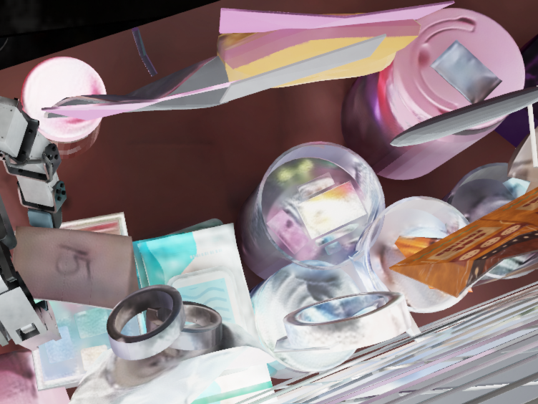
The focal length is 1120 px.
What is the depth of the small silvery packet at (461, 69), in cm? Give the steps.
Actual size ≈ 5.8 cm
Edges: (442, 52), (489, 94)
Size in pixels = √((489 − 442)² + (94 − 52)²) = 63 px
Depth = focal length × actual size ÷ size in pixels = 1120 × 5.8 ÷ 63 = 103.1 cm
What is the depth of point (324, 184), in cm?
108.6
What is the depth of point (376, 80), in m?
1.093
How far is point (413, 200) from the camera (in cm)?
104.8
